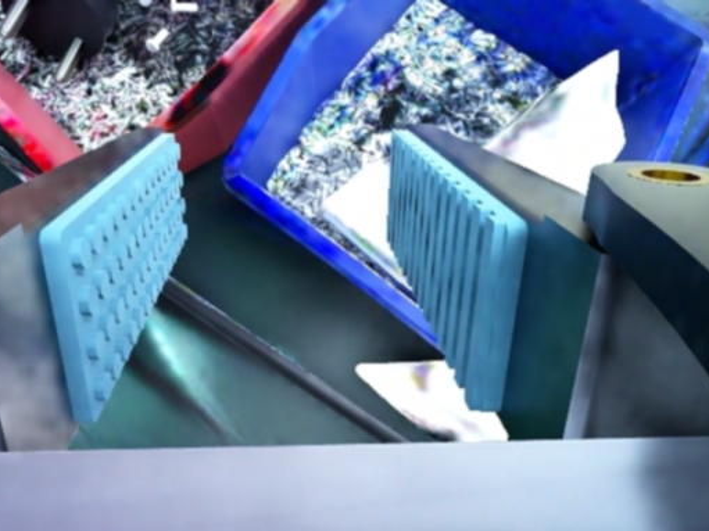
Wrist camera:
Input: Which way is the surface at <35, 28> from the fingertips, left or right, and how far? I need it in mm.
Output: 81 mm left.
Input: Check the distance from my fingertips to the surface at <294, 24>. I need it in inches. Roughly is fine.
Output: 4 in.
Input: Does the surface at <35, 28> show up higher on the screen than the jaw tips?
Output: Yes.
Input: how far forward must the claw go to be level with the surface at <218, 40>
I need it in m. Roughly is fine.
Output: 0.11 m.
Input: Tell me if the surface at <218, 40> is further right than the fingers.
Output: No.
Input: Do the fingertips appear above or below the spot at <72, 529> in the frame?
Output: Above.
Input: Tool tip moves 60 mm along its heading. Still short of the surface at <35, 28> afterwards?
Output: Yes.
